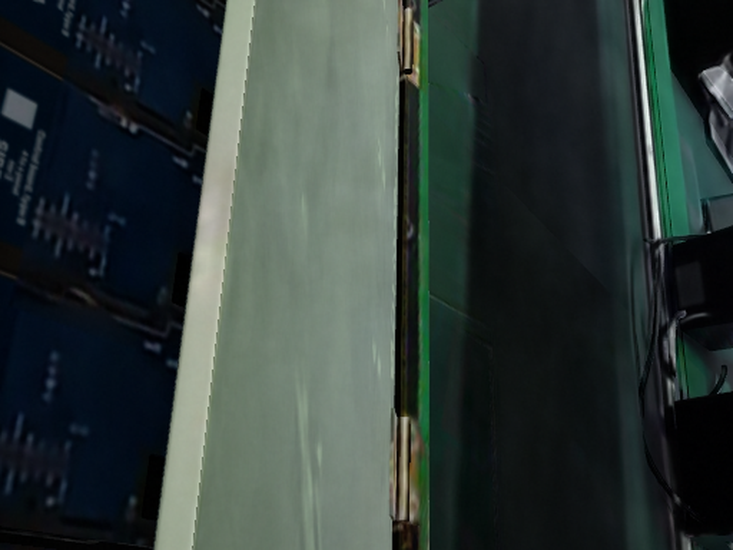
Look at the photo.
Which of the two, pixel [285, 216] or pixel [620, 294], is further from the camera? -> pixel [620, 294]
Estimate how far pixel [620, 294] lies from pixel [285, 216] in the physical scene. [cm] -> ~74.7cm
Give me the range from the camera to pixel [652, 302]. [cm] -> ~85.7cm
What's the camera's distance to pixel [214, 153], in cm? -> ~6.7cm
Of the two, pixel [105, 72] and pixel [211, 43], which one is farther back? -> pixel [211, 43]
